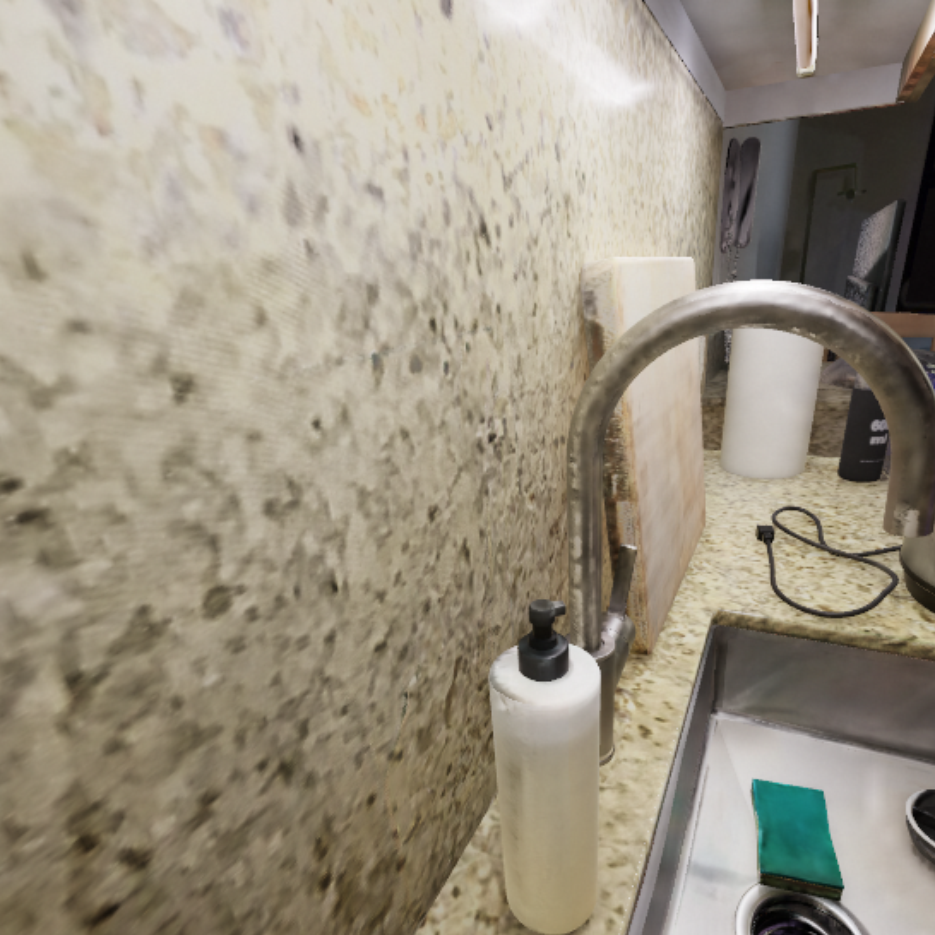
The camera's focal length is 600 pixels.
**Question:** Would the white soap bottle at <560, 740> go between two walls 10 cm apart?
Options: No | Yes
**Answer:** Yes

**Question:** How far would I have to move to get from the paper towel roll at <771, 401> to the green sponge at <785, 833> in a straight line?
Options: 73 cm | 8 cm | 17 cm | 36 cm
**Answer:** 73 cm

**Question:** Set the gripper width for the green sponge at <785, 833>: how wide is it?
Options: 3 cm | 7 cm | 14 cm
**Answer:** 7 cm

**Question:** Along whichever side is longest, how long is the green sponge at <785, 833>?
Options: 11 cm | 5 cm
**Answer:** 11 cm

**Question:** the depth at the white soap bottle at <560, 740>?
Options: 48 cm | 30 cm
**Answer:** 30 cm

